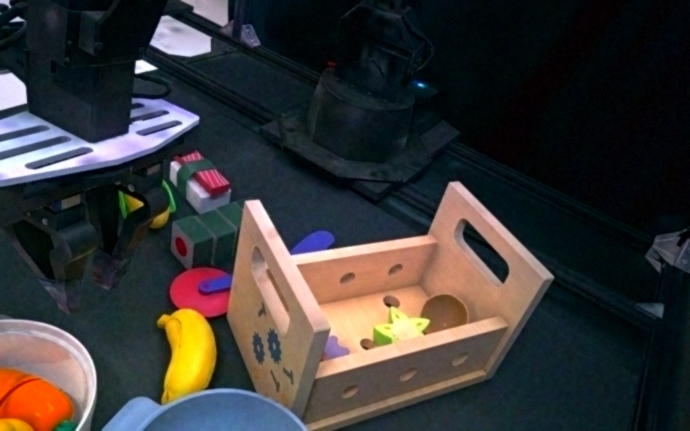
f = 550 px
Prompt: Estimate the camera's range to the spot at [324, 423]. Report lengths in cm. Format: JSON
Response: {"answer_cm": 40.5}

Prompt: Estimate the camera's range to the yellow banana near [198, 372]. Report lengths in cm. Format: JSON
Response: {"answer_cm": 39.3}

Prompt: Estimate the camera's range to the wooden box near [288, 342]. Report lengths in cm. Format: JSON
Response: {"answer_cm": 35.7}

Prompt: Estimate the camera's range to the green sushi slice near [200, 246]. Report lengths in cm. Format: JSON
Response: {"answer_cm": 49.6}

Prompt: Estimate the camera's range to the spot at [277, 117]. Report lengths in cm. Format: JSON
Response: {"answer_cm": 73.7}

